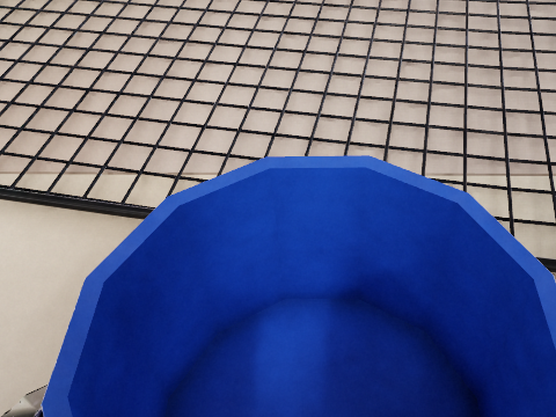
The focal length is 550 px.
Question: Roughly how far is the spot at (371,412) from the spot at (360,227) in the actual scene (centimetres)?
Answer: 4.1

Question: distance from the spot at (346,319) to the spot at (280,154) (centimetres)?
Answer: 6.6

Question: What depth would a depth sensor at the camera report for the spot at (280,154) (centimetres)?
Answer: 18.3

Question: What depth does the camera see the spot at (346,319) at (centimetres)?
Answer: 13.7

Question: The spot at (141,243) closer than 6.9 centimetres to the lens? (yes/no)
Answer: no

